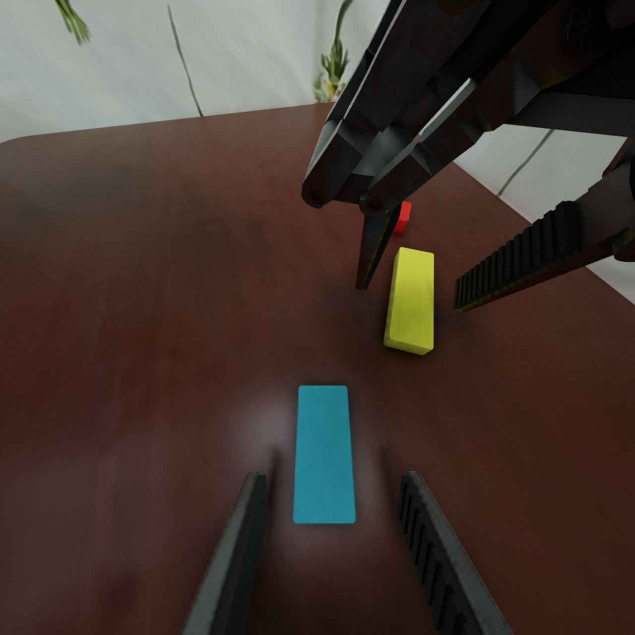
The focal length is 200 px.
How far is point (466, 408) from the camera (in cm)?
12.3
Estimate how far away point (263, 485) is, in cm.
7.5
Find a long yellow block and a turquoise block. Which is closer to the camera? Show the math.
Long yellow block: pixel (408, 321), depth ≈ 13.5 cm
Turquoise block: pixel (321, 500), depth ≈ 9.1 cm
Comparison: 9.1 < 13.5
Closer: turquoise block
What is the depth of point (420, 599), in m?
0.09
